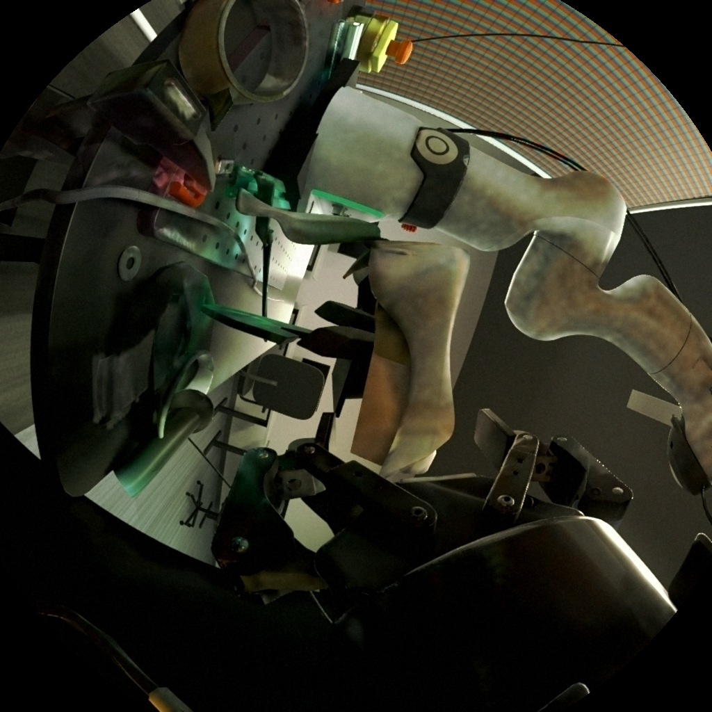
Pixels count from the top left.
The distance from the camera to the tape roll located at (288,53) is 10.1 cm.
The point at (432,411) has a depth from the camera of 15.1 cm.
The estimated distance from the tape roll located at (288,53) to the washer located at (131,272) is 16.8 cm.
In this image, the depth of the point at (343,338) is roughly 15.4 cm.
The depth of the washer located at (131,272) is 11.3 cm.
